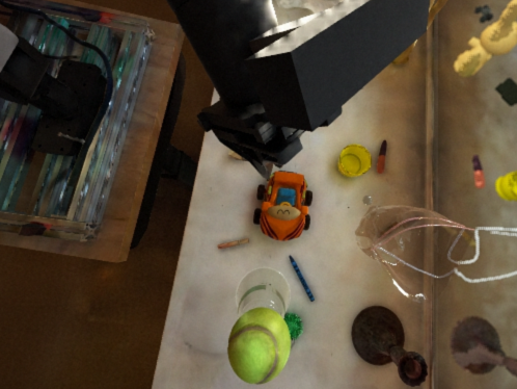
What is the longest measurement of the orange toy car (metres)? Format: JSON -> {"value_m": 0.112}
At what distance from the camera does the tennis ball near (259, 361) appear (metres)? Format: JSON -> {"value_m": 0.178}
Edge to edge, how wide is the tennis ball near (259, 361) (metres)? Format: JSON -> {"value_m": 0.061}
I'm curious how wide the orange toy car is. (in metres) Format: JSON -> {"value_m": 0.073}
